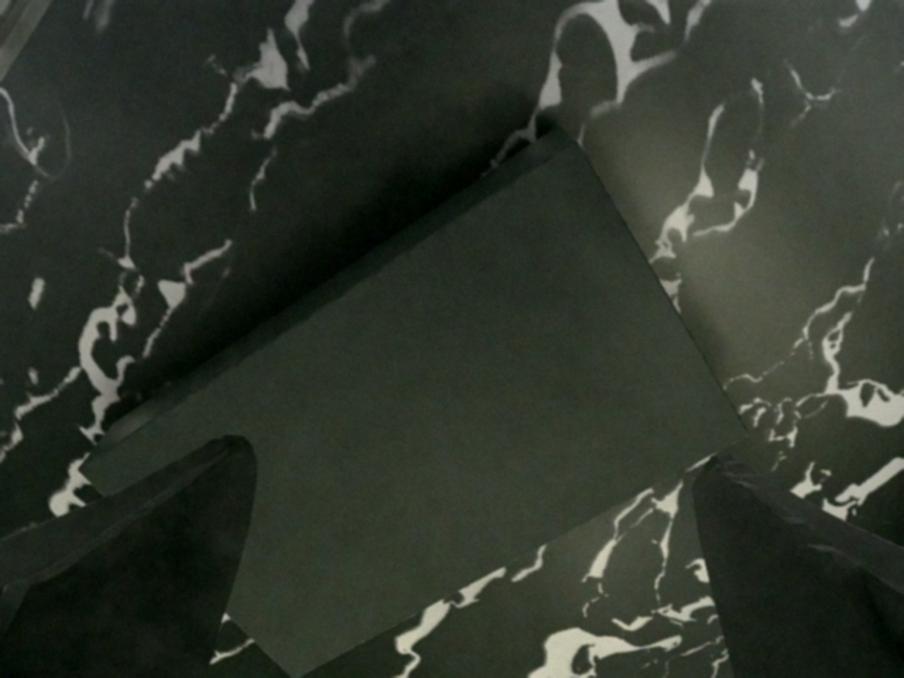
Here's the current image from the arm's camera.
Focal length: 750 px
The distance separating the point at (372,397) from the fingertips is 63 mm.
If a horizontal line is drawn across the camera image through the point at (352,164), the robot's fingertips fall below it.
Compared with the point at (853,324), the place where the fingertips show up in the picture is lower.
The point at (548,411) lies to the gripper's right.
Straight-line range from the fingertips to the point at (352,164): 96 mm.
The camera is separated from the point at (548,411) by 202 mm.
